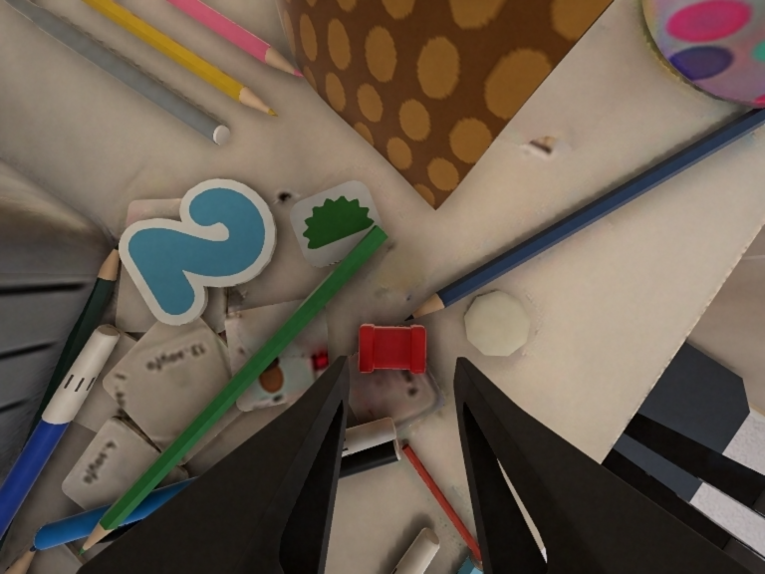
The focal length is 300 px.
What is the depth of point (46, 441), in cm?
11.9
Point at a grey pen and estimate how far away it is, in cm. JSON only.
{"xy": [72, 33], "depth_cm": 12.6}
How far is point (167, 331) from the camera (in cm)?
12.4
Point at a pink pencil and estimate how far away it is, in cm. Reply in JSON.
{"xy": [241, 36], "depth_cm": 12.5}
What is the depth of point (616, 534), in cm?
4.0
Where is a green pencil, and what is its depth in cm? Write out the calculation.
Location: (105, 527)
Edge pixels: (78, 554), (382, 230)
Size in the image = √((382 − 78)² + (554 − 230)²) = 444 px
Actual size ≈ 17.0 cm
Distance from the camera = focal length × actual size / size in the image = 300 × 17.0 / 444 = 11.5 cm
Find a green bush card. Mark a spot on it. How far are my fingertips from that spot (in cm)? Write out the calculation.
Where the fingertips would meet: at (401, 369), depth ≈ 10.8 cm
Green bush card: at (337, 232), depth ≈ 12.6 cm
Forward = object depth − fingertip depth = 12.6 − 10.8 = 1.8 cm
Right of the fingertips ≈ -2.6 cm
Down from the fingertips ≈ -5.3 cm
Straight-line distance = √(forward² + right² + down²) = √(1.8² + (-2.6)² + (-5.3)²) = 6.2 cm
